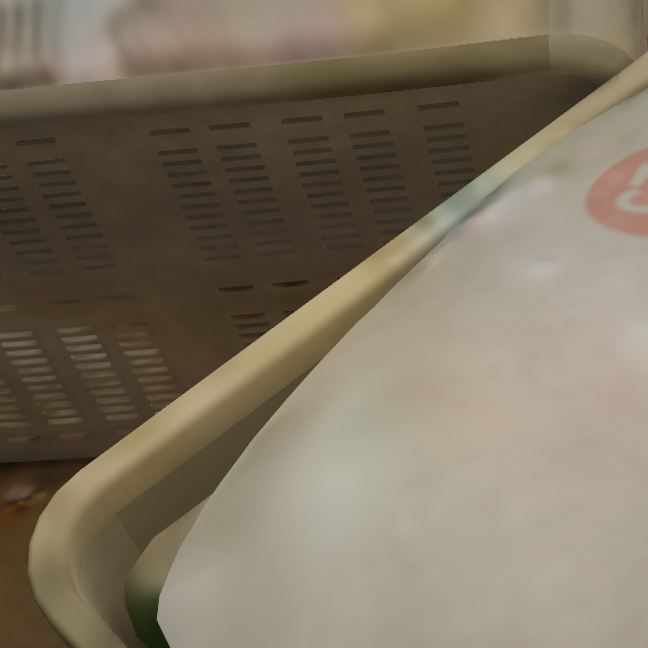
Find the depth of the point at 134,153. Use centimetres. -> 135.5
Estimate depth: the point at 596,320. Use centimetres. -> 111.8
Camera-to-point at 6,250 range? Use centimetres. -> 144.3
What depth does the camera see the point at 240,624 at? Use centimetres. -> 105.6
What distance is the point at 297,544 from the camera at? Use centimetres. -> 107.2
